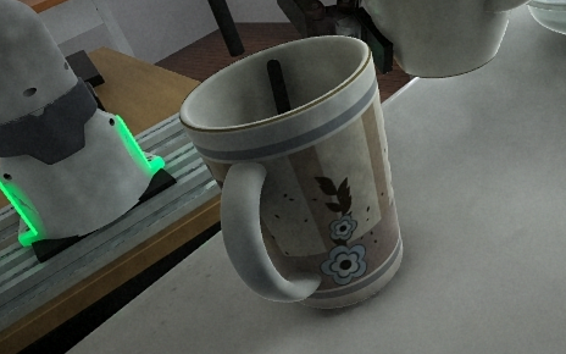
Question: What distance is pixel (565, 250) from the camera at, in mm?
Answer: 241 millimeters from the camera.

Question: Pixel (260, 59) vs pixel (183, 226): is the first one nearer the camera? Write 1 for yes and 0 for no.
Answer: 1

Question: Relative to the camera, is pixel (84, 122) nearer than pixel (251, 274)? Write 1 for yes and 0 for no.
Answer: 0

